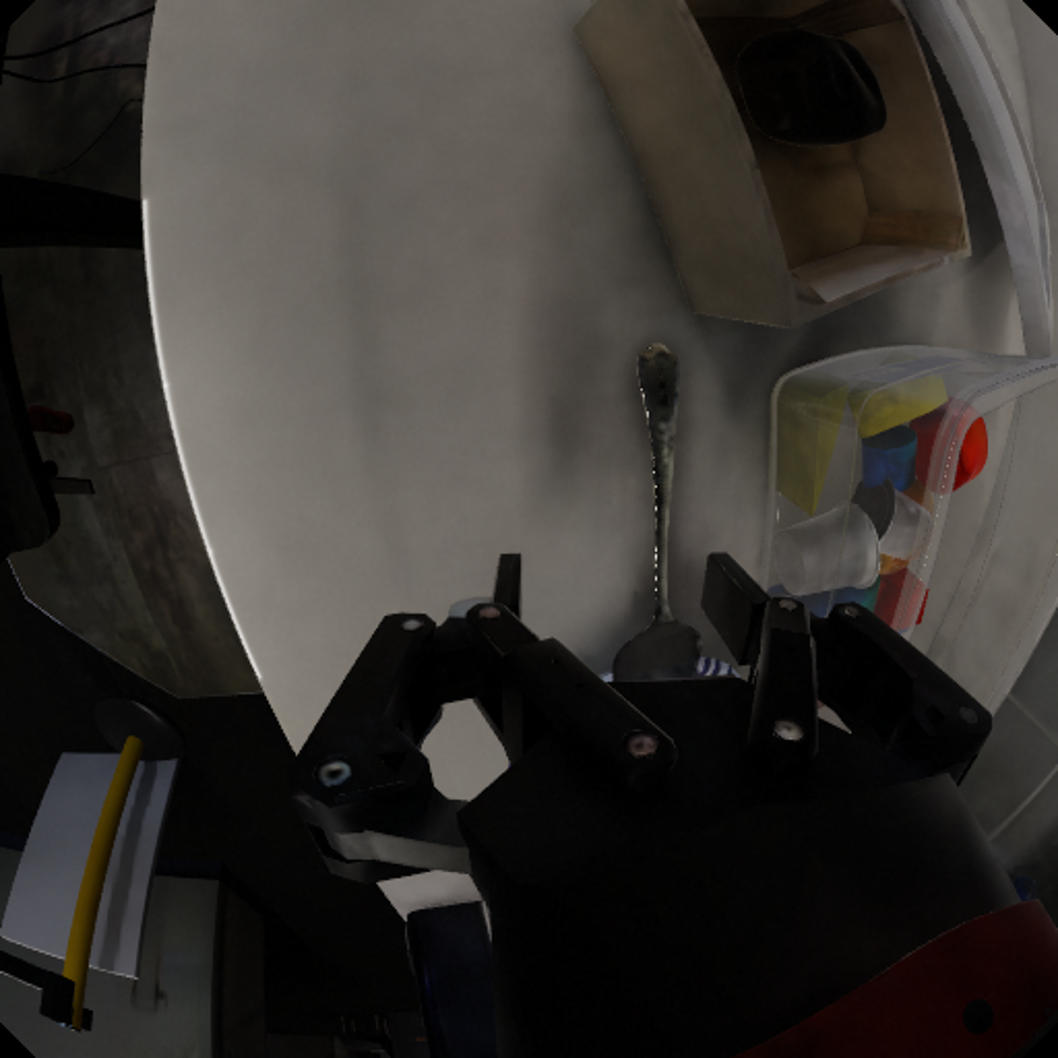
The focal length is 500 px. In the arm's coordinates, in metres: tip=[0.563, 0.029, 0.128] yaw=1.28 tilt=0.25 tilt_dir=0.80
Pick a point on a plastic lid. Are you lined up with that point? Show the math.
Plastic lid: pixel (1038, 329)
Where the gripper would land: (566, 507)
Offset right in the image ≈ 0.253 m
Offset up in the image ≈ 0.120 m
Image right, in the arm's axes = (cos(yaw), sin(yaw)) = (cos(1.28), sin(1.28)) = (0.287, 0.958)
Image up, in the arm's axes = (-sin(yaw), cos(yaw)) = (-0.958, 0.287)
Move = offset right * image right + offset up * image up = 0.253 * (0.287, 0.958) + 0.120 * (-0.958, 0.287) = (-0.042, 0.277) m
Goal = tip + move = (0.563, 0.029) + (-0.042, 0.277) = (0.521, 0.306) m
Length of the move = sqrt((-0.042)^2 + 0.277^2) = 0.280 m
Lined up (within 0.02 m)? 0.280 >= 0.02, so no
